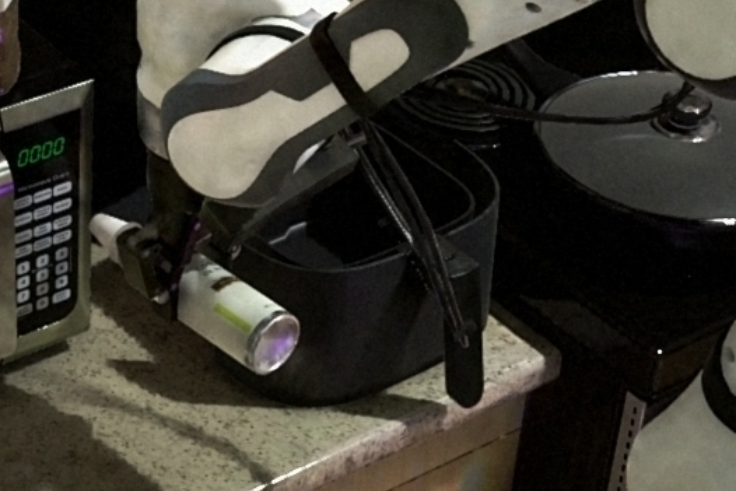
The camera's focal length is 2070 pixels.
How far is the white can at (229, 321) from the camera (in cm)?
163.1
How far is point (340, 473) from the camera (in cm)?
173.4
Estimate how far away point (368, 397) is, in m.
1.785
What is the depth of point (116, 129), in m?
2.097
